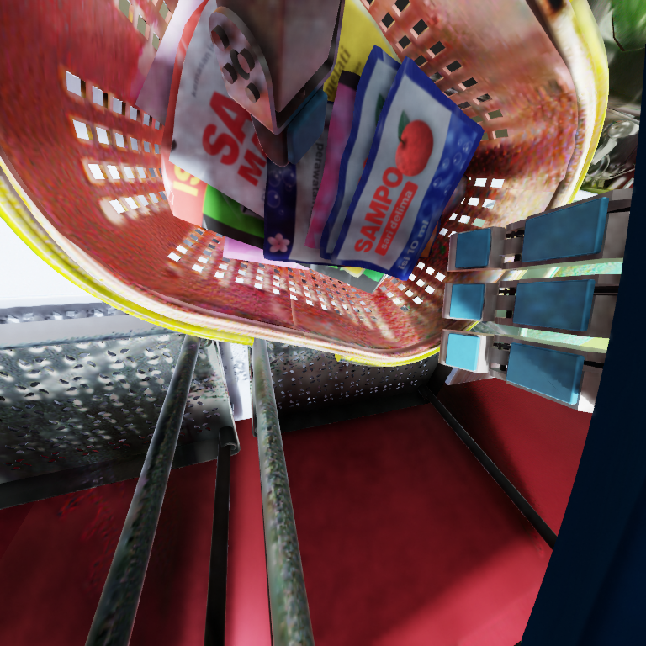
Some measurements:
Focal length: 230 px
Query: Taking depth into account, what's the distance between the black rack at (76,471) and the pink sachet at (338,124)?
Result: It comes to 42.5 cm.
Query: Give me the range from the camera to the black rack at (76,471).
Result: Its depth is about 26.6 cm.
Query: how far away is the pink sachet at (338,124) from the camera in this shot
Result: The camera is 11.3 cm from the pink sachet at (338,124).
Query: what is distance of pixel (623,7) to the camera
Result: Its depth is about 70.7 cm.
Query: Tell me how far into the scene pixel (28,106) sits, measured from the camera.
Result: 7.1 cm.
